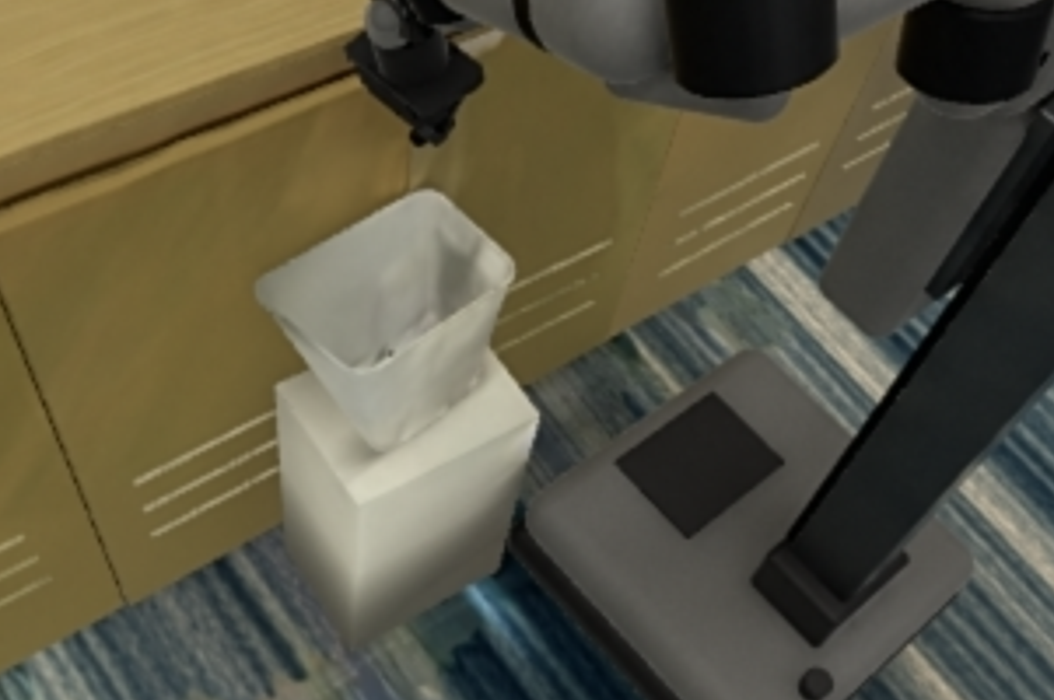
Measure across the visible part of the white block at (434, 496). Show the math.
Actual span ≈ 31.7 cm
Edge pixels: (284, 514), (521, 487)
Span in pixels = √((521 − 284)² + (514 − 487)²) = 239 px
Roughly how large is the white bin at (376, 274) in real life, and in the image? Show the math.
Actual span ≈ 23.3 cm
Edge pixels: (315, 374), (490, 239)
Span in pixels = √((490 − 315)² + (374 − 239)²) = 221 px
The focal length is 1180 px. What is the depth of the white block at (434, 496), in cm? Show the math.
Distance = focal length × actual span / span in pixels = 1180 × 31.7 / 239 = 156.5 cm
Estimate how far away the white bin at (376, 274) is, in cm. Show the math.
Distance = focal length × actual span / span in pixels = 1180 × 23.3 / 221 = 124.4 cm
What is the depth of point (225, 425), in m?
1.39
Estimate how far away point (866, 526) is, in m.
1.35
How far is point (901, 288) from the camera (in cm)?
107.0
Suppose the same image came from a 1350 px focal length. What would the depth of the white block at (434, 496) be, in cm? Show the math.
Distance = focal length × actual span / span in pixels = 1350 × 31.7 / 239 = 179.1 cm
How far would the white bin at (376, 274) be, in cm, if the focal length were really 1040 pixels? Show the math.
Distance = focal length × actual span / span in pixels = 1040 × 23.3 / 221 = 109.6 cm
